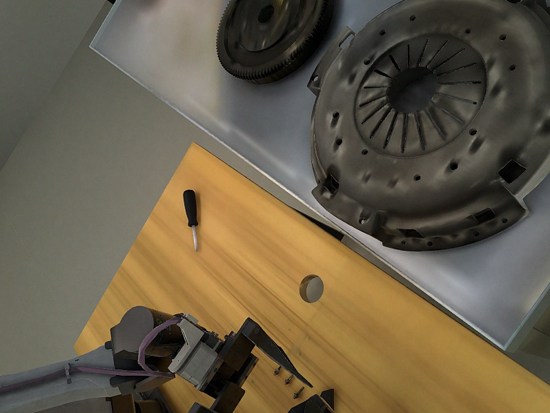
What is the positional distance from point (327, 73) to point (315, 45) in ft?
0.490

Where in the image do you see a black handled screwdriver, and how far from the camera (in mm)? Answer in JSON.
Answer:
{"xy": [190, 213], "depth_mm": 1109}

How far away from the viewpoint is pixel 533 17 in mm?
650

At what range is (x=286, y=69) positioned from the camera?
966 mm

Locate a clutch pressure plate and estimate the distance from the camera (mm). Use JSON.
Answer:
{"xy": [513, 127], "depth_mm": 616}

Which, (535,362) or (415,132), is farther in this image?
(535,362)

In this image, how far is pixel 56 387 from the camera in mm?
656

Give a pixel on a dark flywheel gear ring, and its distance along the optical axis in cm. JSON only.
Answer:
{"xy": [286, 33], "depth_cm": 96.4}

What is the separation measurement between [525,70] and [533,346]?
1.346 ft

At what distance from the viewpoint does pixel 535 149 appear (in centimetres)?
60.1

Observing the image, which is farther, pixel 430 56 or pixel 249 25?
pixel 249 25

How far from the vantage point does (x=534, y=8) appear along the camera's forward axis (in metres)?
0.668

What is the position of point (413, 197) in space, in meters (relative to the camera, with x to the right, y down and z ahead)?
(0.190, -0.013, 0.670)

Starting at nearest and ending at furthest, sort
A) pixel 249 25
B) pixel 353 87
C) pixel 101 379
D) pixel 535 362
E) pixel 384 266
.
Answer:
pixel 101 379 < pixel 353 87 < pixel 249 25 < pixel 535 362 < pixel 384 266

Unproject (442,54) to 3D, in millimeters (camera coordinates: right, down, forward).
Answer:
(242, -218, 701)

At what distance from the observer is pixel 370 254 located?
1662 millimetres

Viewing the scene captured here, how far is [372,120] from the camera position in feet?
2.433

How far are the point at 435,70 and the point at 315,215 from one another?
3.838 feet

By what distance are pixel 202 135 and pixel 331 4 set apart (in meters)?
1.467

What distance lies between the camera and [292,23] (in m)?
0.959
